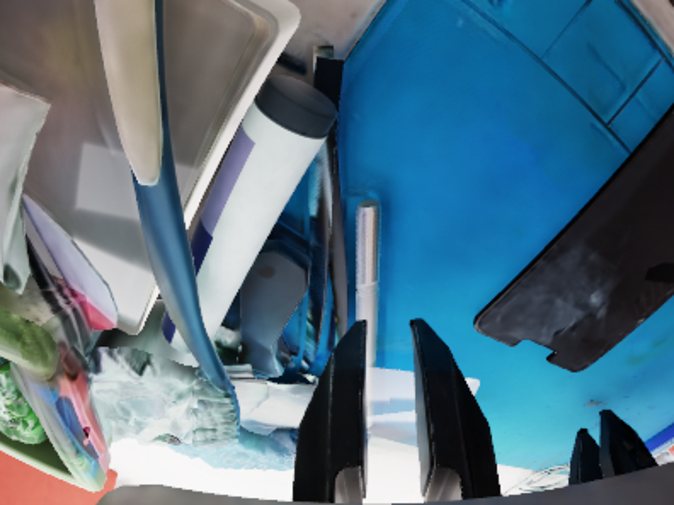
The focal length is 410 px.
Along the camera's viewing axis, the black tweezers at 320,245 is 4.6 inches out.
Along the camera's viewing axis, the point at 647,262 is 4.6 inches out.
Along the camera's viewing axis, the black phone screen at 664,211 is 4.1 inches out.
Along the camera's viewing axis, the silver rod at 371,293 is 5.0 inches out.
